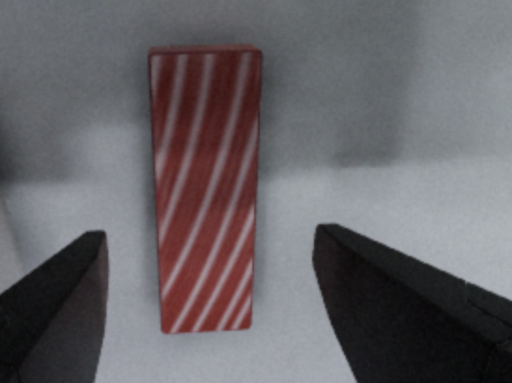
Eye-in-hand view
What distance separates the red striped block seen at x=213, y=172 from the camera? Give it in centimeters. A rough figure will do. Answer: Roughly 12 cm from the viewpoint.
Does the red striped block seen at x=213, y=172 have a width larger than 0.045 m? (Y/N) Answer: N.
